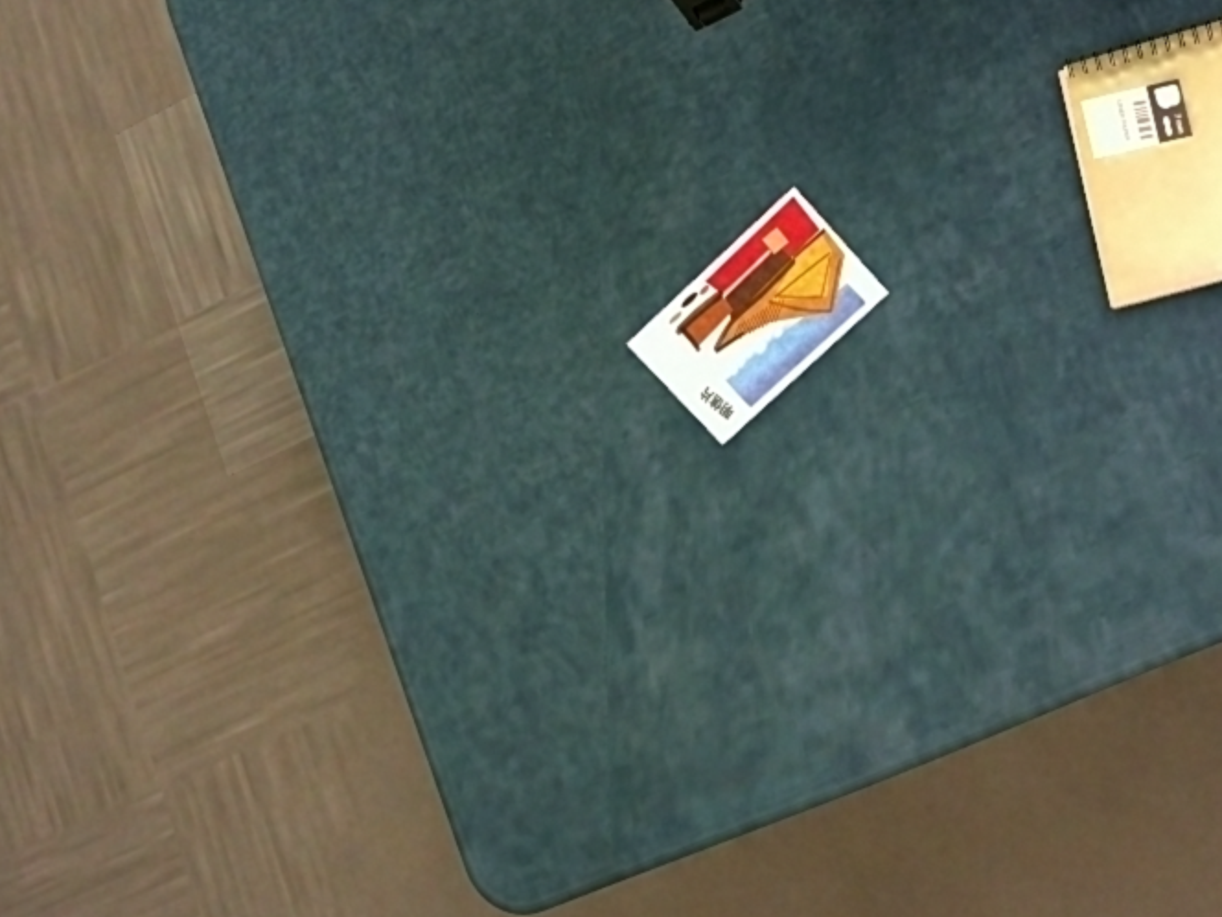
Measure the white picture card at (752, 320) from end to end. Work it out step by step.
Real size ≈ 14.5 cm
Edge pixels: (673, 393), (840, 240)
Size in pixels = √((840 - 673)² + (393 - 240)²) = 226 px
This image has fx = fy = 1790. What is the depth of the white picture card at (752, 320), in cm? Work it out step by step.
Depth = focal length · real size / size in pixels = 1790 · 14.5 / 226 = 114.8 cm
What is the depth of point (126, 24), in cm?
217.5
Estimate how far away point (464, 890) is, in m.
1.927
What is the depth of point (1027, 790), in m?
1.788
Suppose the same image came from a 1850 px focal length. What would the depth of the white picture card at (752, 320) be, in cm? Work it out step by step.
Depth = focal length · real size / size in pixels = 1850 · 14.5 / 226 = 118.7 cm
